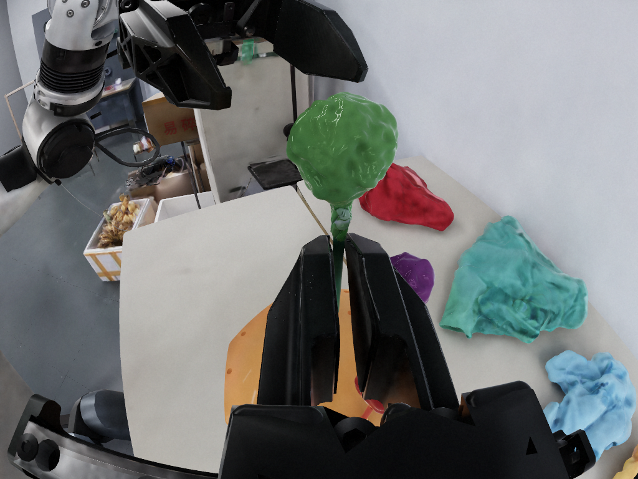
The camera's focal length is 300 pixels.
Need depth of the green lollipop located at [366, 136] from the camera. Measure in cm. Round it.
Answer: 6 centimeters.
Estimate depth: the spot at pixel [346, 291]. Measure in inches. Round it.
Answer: 9 inches.
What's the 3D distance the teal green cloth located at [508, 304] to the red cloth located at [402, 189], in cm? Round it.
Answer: 30 centimeters.
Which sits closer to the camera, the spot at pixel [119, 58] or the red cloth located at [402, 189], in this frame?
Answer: The spot at pixel [119, 58].
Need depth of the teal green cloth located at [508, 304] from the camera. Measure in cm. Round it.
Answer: 39 centimeters.
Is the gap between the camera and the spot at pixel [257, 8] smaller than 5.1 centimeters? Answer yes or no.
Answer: No.
